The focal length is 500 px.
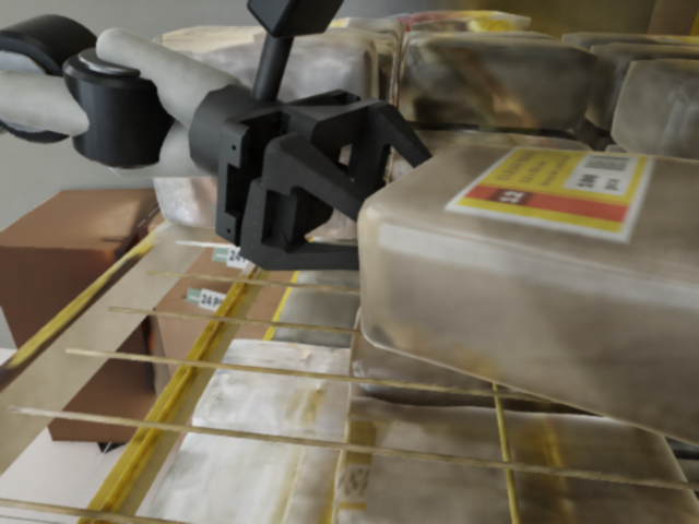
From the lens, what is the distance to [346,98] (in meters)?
0.296

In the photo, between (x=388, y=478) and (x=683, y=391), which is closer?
(x=683, y=391)

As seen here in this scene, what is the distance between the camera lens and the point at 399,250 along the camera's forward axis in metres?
0.193

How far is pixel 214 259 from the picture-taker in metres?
1.003

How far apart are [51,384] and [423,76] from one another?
1.309 feet

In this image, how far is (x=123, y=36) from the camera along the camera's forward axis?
266 mm

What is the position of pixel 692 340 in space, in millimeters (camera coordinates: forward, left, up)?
(149, -102, -23)

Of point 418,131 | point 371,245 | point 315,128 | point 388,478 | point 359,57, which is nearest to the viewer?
point 371,245

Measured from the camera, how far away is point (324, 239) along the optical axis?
0.735 meters

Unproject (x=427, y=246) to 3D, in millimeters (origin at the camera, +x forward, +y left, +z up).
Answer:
(185, -29, 6)

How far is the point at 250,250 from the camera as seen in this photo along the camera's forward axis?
0.246 m

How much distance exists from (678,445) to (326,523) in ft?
0.910

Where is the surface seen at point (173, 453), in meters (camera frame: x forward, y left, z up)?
(1.294, 0.455, -0.494)

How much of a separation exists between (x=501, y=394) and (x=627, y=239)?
159 mm

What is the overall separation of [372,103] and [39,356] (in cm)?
24.3

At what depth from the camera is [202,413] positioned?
436 mm

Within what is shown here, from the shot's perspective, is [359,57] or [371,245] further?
[359,57]

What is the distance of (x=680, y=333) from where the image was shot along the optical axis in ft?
0.492

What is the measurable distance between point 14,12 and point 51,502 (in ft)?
3.655

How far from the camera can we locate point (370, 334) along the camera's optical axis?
21.8cm

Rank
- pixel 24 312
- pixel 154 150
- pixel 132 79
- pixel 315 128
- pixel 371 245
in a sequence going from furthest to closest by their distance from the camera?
1. pixel 24 312
2. pixel 154 150
3. pixel 132 79
4. pixel 315 128
5. pixel 371 245

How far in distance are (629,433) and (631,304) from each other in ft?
0.809

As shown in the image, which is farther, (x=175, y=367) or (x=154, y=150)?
(x=175, y=367)
